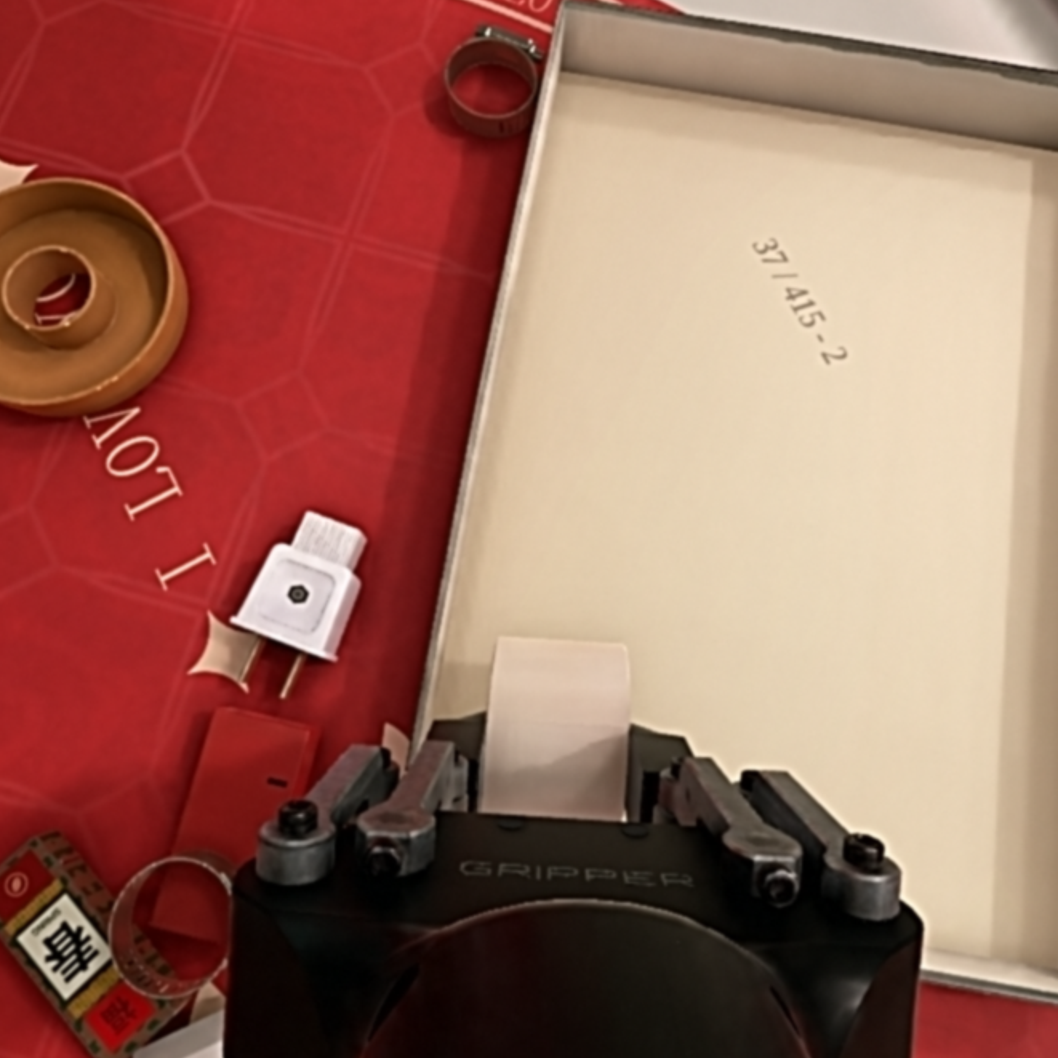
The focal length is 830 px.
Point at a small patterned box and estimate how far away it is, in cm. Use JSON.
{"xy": [50, 895], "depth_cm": 24.2}
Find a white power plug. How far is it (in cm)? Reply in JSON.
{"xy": [316, 573], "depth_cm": 25.8}
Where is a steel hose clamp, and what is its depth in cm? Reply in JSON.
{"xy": [120, 938], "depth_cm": 23.1}
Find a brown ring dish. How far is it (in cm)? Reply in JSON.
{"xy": [84, 228], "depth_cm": 30.1}
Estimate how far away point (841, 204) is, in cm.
30.9
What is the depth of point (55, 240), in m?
0.299
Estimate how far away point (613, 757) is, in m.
0.199
